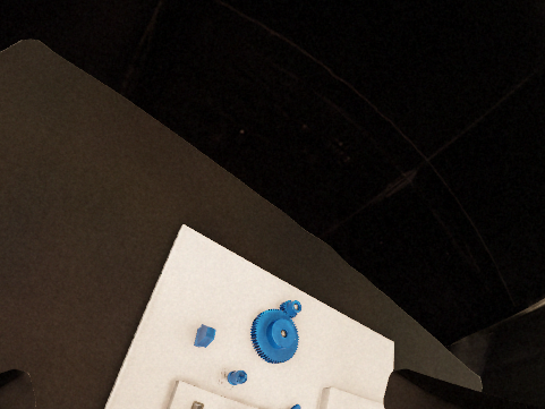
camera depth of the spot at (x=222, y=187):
17 inches
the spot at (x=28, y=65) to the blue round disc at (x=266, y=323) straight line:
18 inches
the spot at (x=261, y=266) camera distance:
16 inches
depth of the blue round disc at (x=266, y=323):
13 inches
